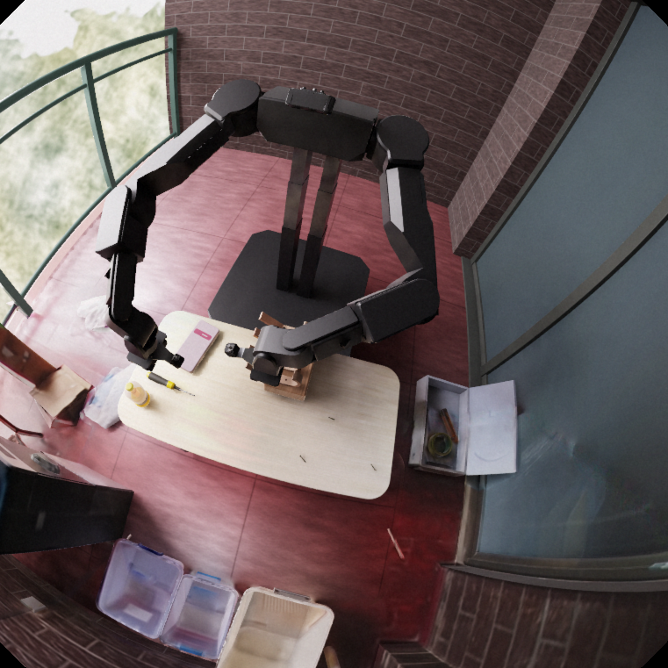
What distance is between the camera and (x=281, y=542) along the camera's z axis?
1.031 meters

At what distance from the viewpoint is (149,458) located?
42.27 inches

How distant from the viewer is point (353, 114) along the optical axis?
0.553 m

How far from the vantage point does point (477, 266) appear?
200.6 cm

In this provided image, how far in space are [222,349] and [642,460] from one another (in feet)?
4.287

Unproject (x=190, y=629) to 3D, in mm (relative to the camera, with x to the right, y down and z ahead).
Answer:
(-559, 1150, 733)

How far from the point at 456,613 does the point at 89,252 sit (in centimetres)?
265.2

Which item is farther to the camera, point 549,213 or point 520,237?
point 520,237

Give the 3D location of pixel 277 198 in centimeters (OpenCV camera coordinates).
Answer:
(-38.8, -93.5, 200.6)

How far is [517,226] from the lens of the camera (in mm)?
1553

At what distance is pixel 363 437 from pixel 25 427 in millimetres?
1594

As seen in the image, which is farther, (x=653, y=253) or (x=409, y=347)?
(x=409, y=347)

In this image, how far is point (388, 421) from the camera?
2.918 ft

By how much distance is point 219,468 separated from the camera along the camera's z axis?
1129 mm

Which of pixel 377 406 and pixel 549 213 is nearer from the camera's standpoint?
pixel 377 406

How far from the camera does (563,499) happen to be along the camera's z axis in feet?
2.547

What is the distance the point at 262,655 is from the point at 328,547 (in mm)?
580
